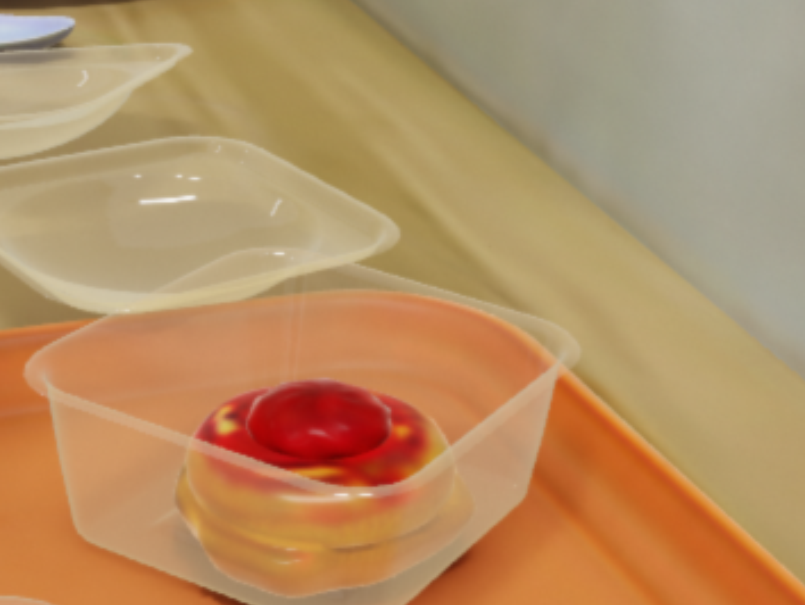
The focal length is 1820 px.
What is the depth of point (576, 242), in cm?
42.3
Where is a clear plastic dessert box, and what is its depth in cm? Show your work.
Location: (394, 344)
Endpoints: (66, 334), (513, 507)
Size in the image = sqrt((513 - 66)^2 + (507 - 334)^2) = 479 px
Real size ≈ 7.5 cm
Depth = focal length * real size / size in the image = 1820 * 7.5 / 479 = 28.5 cm
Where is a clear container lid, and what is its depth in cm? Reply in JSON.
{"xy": [21, 119], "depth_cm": 39.0}
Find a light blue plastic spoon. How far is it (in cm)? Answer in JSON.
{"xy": [21, 32], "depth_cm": 51.8}
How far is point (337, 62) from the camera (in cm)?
53.4
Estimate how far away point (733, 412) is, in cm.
35.1
